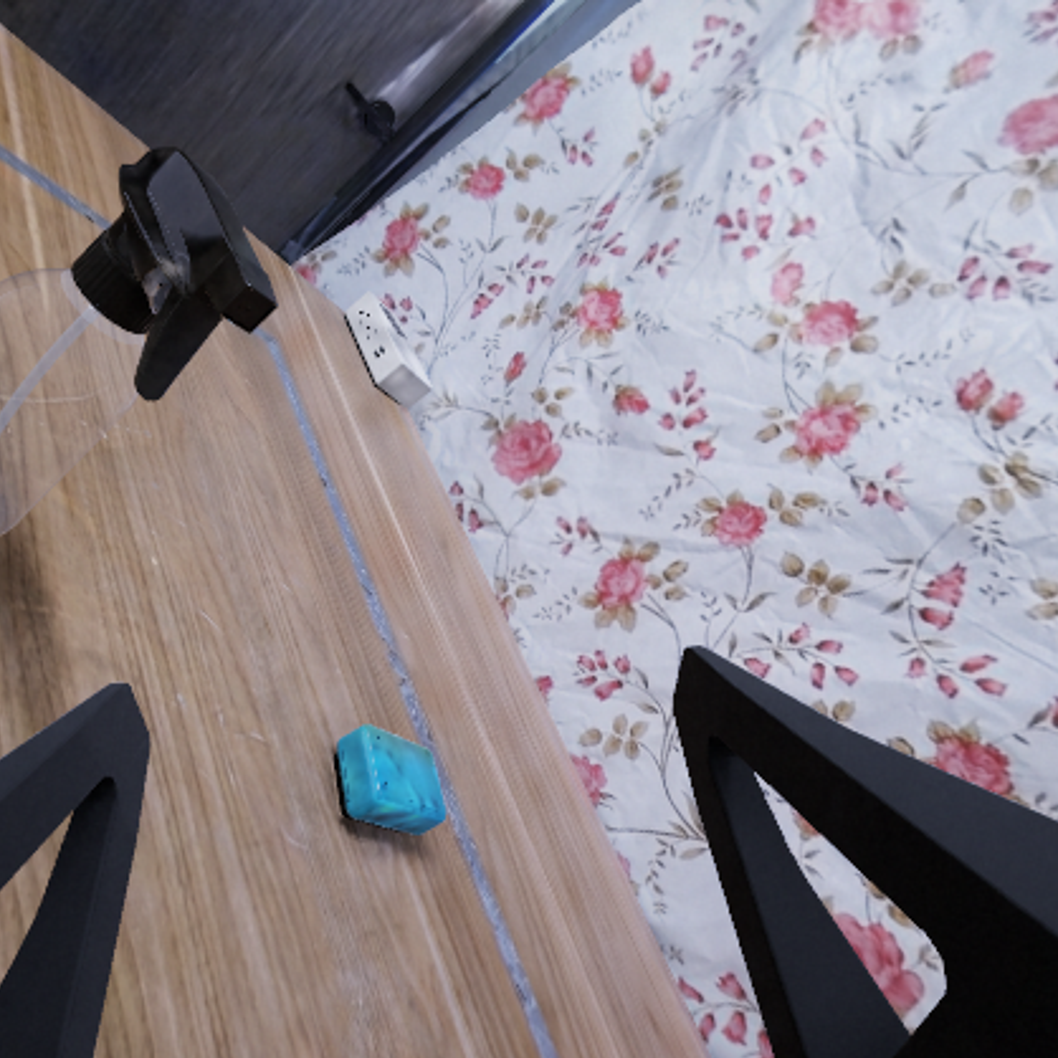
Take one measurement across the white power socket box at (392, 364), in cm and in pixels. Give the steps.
Actual size ~ 15.4 cm
Edges: (359, 298), (412, 404)
Size in the image = sqrt((412 - 359)**2 + (404 - 298)**2) = 119 px
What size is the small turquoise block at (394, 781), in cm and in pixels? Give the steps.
Actual size ~ 7.0 cm
Edges: (334, 765), (442, 794)
Size in the image = sqrt((442 - 334)**2 + (794 - 765)**2) = 112 px
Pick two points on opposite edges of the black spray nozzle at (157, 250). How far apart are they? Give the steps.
Actual size ~ 6.0 cm
Edges: (119, 183), (207, 337)
Size in the image = sqrt((207 - 119)**2 + (337 - 183)**2) = 177 px
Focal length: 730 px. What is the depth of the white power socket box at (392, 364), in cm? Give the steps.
Distance = focal length * actual size / size in the image = 730 * 15.4 / 119 = 94.5 cm
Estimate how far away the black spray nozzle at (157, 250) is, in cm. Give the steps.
Distance = focal length * actual size / size in the image = 730 * 6.0 / 177 = 24.7 cm
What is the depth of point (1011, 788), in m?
0.582
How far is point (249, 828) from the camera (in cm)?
35.3
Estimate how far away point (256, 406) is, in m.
0.611
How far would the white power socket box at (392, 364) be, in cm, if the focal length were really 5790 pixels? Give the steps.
Distance = focal length * actual size / size in the image = 5790 * 15.4 / 119 = 749.3 cm
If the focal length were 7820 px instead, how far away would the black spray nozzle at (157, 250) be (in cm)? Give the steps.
Distance = focal length * actual size / size in the image = 7820 * 6.0 / 177 = 265.1 cm
